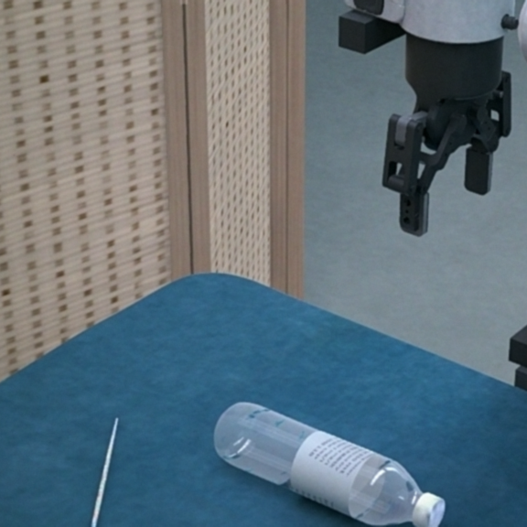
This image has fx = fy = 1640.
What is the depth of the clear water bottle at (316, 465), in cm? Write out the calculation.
True span ≈ 5.9 cm
Edges: (304, 495), (330, 434)
Apparent span = √((330 − 304)² + (495 − 434)²) = 66 px
Depth = focal length × true span / apparent span = 1640 × 5.9 / 66 = 146.6 cm
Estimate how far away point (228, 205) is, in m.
2.52
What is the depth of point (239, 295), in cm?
181.9
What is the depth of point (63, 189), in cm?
217.8
